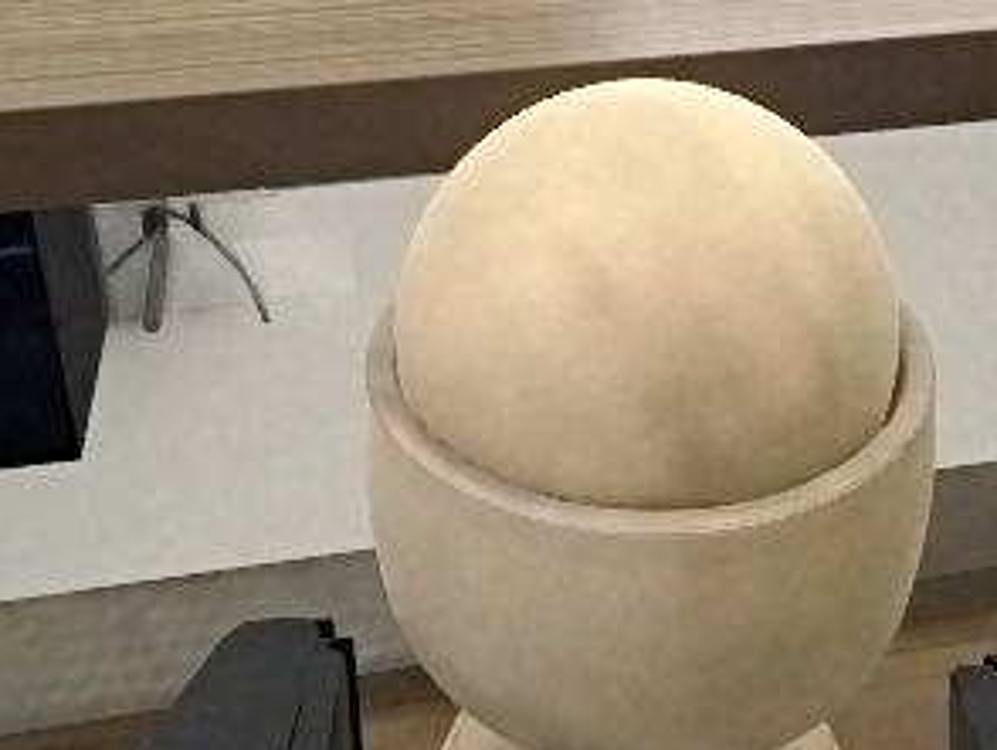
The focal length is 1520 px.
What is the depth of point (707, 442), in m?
0.108
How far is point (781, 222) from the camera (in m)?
0.111
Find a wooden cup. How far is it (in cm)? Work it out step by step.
Position in the image: (673, 734)
Edge pixels: (410, 647), (887, 644)
Apparent size = √((887 - 410)² + (647 - 644)²) = 477 px
Real size ≈ 3.9 cm
Depth = focal length · real size / apparent size = 1520 · 3.9 / 477 = 12.4 cm
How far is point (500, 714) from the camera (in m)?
0.120
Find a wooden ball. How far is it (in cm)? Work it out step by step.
Position in the image: (730, 269)
Edge pixels: (397, 295), (894, 295)
Apparent size = 894 - 397 = 497 px
Real size ≈ 3.8 cm
Depth = focal length · real size / apparent size = 1520 · 3.8 / 497 = 11.6 cm
